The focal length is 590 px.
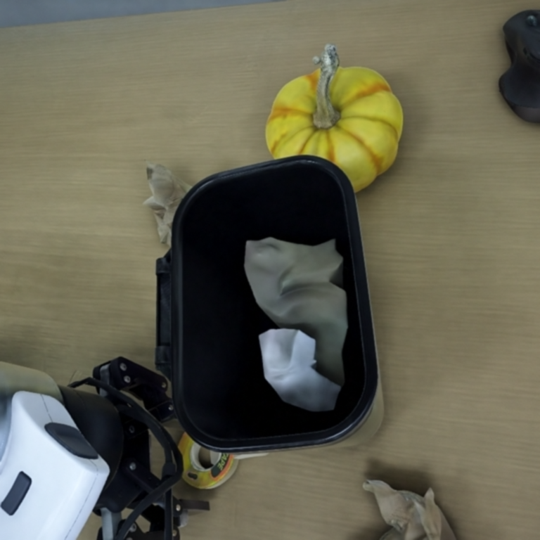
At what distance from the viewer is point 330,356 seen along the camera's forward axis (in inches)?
18.45

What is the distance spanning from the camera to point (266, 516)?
48.5 centimetres

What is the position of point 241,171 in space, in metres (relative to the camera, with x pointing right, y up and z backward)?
(-0.020, 0.069, -0.411)

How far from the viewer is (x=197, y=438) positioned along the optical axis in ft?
1.159

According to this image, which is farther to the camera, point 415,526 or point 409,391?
point 409,391

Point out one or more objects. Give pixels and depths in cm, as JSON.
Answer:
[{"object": "brown crumpled paper", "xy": [401, 507], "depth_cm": 44.3}, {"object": "yellow pumpkin", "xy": [311, 119], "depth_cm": 53.5}, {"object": "white tissue", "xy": [291, 361], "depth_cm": 43.3}]

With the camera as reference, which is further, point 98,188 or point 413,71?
point 98,188

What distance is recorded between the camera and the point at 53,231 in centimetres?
65.5

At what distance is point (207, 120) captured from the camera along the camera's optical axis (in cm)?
64.9

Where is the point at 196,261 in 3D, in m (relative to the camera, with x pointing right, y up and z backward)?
(-0.054, 0.006, -0.429)

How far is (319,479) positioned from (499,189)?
0.299m

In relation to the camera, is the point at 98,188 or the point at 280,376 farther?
the point at 98,188

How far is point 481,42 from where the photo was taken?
23.07 inches

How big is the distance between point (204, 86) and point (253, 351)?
0.327m

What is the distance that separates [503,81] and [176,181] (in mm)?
323

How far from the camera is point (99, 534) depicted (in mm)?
399

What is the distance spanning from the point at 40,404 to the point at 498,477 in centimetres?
33.6

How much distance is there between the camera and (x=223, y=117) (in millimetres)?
645
